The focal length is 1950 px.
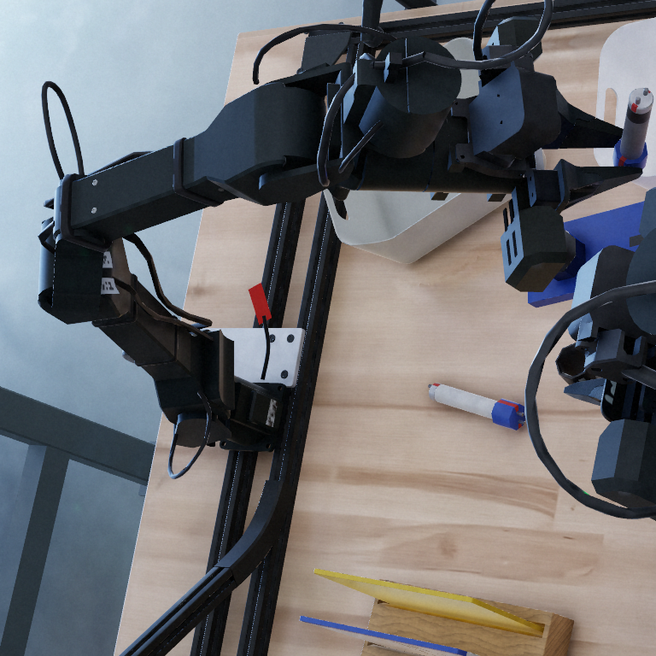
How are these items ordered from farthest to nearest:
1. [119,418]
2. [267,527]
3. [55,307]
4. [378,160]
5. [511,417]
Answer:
1. [119,418]
2. [267,527]
3. [511,417]
4. [55,307]
5. [378,160]

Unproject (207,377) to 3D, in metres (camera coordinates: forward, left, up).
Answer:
(1.673, 0.103, -0.043)

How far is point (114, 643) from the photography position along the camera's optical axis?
10.129 ft

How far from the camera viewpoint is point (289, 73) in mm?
1959

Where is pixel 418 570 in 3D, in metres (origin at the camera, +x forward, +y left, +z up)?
(1.675, -0.078, -0.208)

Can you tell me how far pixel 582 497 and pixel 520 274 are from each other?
0.394m

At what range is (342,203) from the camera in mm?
1853

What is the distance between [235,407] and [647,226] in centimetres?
71.3

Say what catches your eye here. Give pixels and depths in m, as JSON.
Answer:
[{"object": "grey rod", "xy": [630, 150], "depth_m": 1.337}]

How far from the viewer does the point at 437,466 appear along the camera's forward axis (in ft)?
5.564

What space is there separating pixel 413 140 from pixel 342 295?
578mm

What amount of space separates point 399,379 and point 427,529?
14.7cm

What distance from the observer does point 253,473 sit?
1.822m

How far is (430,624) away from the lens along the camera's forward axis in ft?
5.274

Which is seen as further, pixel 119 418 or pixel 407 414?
pixel 119 418

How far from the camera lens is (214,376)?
167.0 cm

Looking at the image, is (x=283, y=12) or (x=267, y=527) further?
(x=283, y=12)

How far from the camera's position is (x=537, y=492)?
5.328 feet
